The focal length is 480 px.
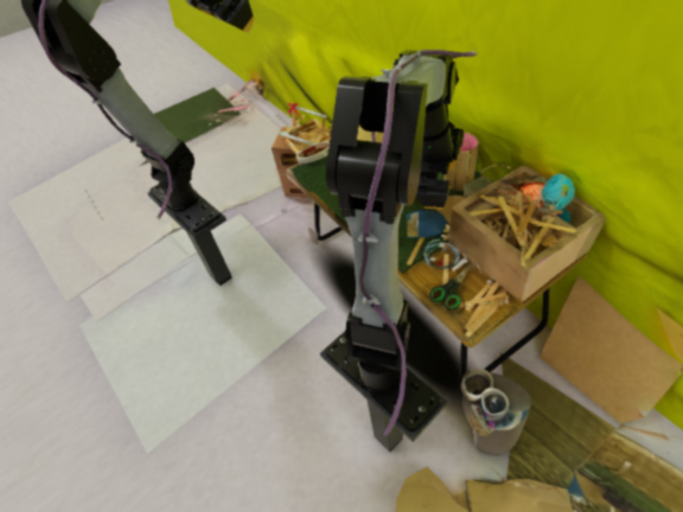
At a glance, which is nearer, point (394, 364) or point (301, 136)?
point (394, 364)

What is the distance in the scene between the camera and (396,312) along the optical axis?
2.135 feet

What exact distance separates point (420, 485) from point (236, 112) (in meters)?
1.45

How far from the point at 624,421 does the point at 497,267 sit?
0.43 metres

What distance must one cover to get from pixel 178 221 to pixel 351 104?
69.0 cm

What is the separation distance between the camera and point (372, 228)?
548 mm

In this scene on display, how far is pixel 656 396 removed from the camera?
886mm

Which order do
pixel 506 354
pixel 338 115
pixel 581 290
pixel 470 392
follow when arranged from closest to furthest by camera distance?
pixel 338 115, pixel 470 392, pixel 581 290, pixel 506 354

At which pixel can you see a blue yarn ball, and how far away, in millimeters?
(559,184), 812 millimeters

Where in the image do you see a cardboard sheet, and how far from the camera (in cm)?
(634,388), 91.2 cm

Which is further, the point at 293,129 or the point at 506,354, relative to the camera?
the point at 293,129

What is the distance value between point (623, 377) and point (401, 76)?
2.533 ft

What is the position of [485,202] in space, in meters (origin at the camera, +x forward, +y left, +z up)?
(0.880, -0.267, 0.100)

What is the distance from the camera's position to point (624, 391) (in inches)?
36.51

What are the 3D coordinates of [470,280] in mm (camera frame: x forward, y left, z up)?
(890, -240, -45)

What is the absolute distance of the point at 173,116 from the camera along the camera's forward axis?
1853 millimetres

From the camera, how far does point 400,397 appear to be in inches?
24.97

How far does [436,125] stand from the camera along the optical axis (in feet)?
2.43

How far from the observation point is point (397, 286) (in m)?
0.65
